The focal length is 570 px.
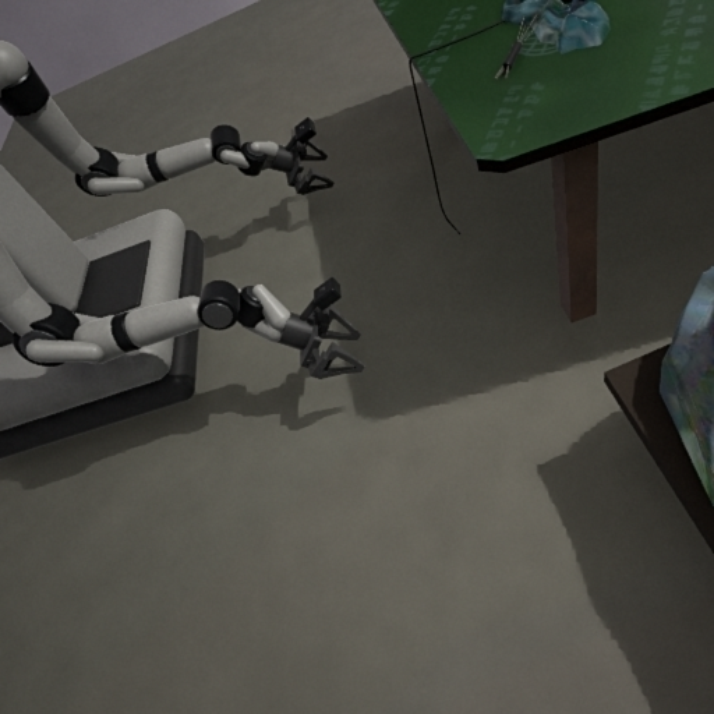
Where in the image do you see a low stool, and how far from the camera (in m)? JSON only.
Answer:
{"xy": [663, 437], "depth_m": 0.649}

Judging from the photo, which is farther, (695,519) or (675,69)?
(675,69)

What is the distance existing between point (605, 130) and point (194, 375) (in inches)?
32.59

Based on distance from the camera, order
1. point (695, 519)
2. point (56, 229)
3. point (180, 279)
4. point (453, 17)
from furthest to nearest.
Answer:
point (180, 279) > point (56, 229) > point (453, 17) > point (695, 519)

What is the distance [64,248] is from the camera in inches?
44.46

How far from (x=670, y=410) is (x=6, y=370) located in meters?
1.139

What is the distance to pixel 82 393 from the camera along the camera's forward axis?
1.058m

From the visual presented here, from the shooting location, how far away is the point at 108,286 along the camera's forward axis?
1158mm

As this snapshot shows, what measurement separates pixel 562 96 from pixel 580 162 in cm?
9.7

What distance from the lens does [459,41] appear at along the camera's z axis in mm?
833

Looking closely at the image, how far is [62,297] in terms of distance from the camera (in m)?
1.084

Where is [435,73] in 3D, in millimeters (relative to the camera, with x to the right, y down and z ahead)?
(111, -400, 803)

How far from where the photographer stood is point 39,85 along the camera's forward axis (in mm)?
1037

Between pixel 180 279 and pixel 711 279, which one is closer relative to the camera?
pixel 711 279

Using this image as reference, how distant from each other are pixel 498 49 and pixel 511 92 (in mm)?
116

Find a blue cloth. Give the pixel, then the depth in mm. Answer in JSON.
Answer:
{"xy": [555, 17], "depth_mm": 778}

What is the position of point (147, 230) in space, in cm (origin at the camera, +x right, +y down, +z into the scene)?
(-46.1, -27.7, 125.2)

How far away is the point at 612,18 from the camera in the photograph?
0.743 m

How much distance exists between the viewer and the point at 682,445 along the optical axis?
0.637 meters
